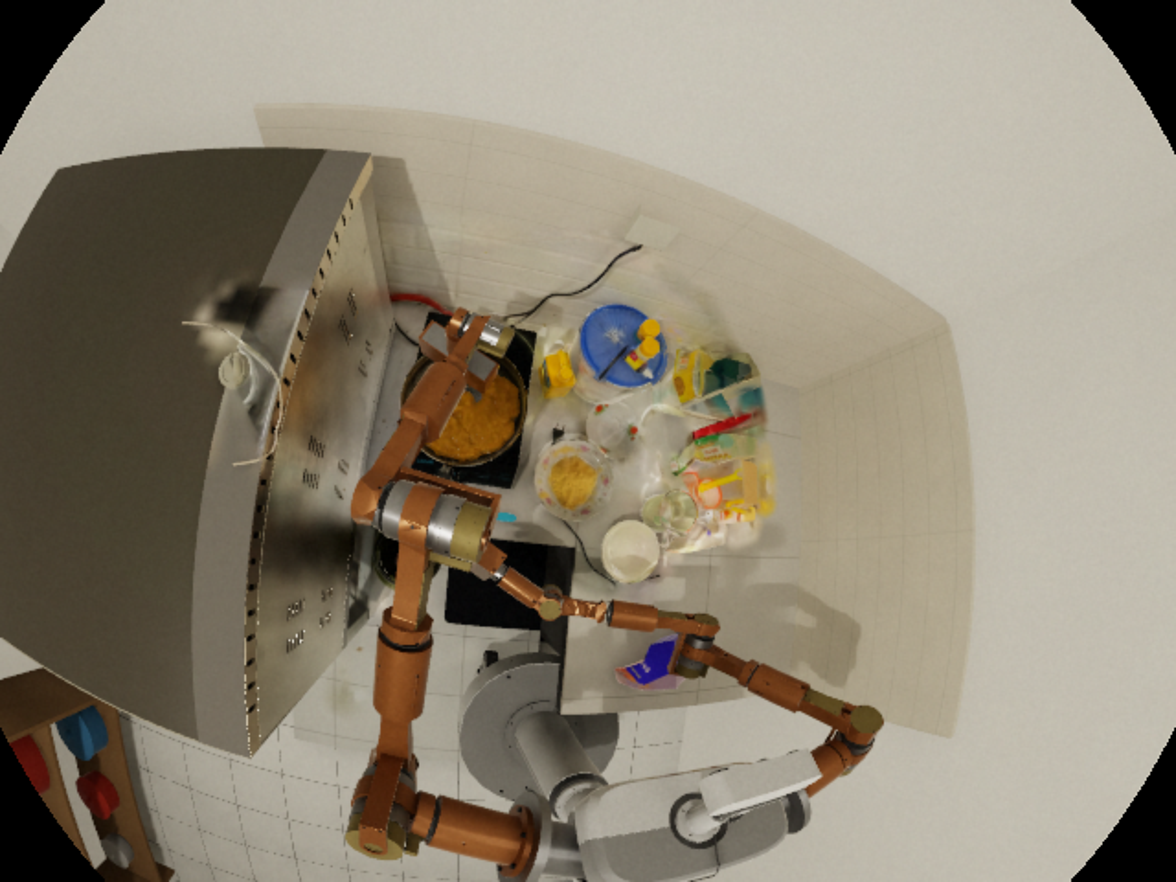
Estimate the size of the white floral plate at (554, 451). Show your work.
Real size ≈ 20.4 cm
Edge pixels: (574, 439), (574, 521)
Apparent size = 521 − 439 = 82 px
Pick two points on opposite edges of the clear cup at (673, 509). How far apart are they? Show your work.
Real size ≈ 13.5 cm
Edge pixels: (648, 526), (693, 498)
Apparent size = √((693 − 648)² + (526 − 498)²) = 53 px
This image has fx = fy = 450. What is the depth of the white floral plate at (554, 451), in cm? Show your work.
Distance from the camera = focal length × real size ÷ apparent size = 450 × 20.4 ÷ 82 = 112.0 cm
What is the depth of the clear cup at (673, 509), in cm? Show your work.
Distance from the camera = focal length × real size ÷ apparent size = 450 × 13.5 ÷ 53 = 114.6 cm
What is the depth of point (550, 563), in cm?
164.6
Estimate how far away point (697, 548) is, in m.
1.154
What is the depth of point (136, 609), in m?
0.306
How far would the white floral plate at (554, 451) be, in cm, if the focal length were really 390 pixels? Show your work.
Distance from the camera = focal length × real size ÷ apparent size = 390 × 20.4 ÷ 82 = 97.0 cm
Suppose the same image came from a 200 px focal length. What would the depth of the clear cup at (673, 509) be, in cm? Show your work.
Distance from the camera = focal length × real size ÷ apparent size = 200 × 13.5 ÷ 53 = 50.9 cm
